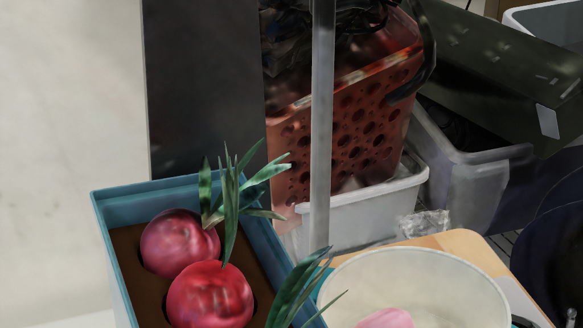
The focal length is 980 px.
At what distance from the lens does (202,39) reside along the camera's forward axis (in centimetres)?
58.7

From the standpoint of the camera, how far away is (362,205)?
4.616ft

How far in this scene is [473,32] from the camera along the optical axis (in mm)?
1529

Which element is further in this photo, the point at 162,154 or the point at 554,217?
the point at 554,217

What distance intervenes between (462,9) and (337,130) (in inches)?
15.19

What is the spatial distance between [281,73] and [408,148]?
0.264 metres

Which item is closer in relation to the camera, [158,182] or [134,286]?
[134,286]

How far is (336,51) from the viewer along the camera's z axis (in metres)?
1.352

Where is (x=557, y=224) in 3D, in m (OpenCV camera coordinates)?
(0.337, 0.076, 1.243)

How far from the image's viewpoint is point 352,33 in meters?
1.315

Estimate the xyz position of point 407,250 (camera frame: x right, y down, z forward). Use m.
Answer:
(0.080, 0.059, 0.674)

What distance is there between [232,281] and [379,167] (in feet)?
2.921

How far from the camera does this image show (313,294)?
0.641 meters

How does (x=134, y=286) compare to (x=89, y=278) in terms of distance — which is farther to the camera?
(x=89, y=278)

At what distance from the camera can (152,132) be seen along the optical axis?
0.610 m

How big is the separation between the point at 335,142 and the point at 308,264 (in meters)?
0.864

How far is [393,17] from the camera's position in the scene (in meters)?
1.377
